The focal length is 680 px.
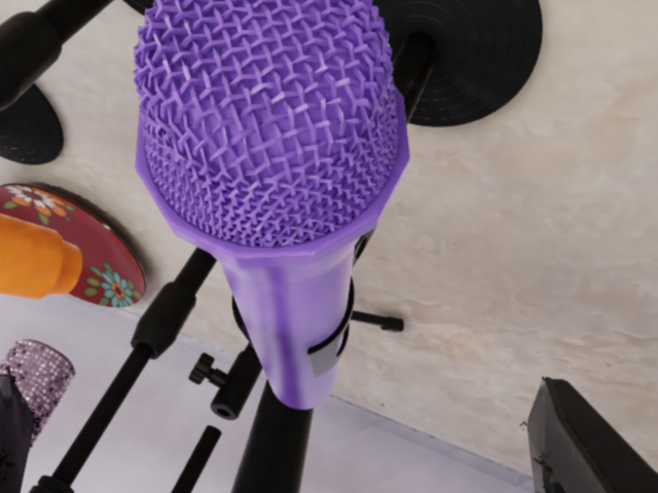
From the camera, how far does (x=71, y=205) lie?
22.87 inches

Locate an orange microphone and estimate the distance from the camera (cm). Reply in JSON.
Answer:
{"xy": [22, 256], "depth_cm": 26.0}

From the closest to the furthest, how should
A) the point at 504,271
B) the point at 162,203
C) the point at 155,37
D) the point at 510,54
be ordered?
the point at 155,37
the point at 162,203
the point at 510,54
the point at 504,271

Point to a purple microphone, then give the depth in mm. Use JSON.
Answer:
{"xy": [261, 49], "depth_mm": 98}

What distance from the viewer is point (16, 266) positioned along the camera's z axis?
0.850 feet

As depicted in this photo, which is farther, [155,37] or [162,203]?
[162,203]

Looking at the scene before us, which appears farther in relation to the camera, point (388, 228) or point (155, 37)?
point (388, 228)

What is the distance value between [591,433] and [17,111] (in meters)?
0.51

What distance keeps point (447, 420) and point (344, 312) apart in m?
0.47

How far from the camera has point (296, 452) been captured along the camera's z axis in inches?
13.55

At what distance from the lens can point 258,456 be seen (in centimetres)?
33.6

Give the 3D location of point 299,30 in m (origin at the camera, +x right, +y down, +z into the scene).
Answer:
(-0.004, -0.031, 0.097)

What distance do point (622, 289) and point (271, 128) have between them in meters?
0.40

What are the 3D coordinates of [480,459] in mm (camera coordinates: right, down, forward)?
(157, 221, 704)

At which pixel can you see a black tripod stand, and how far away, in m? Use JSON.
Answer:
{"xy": [246, 365], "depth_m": 0.417}

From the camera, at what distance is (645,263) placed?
1.356 ft

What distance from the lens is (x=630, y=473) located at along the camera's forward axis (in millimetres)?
95

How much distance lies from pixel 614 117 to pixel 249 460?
0.26m

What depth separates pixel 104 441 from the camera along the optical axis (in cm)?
66.3

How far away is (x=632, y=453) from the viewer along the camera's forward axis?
0.328 ft
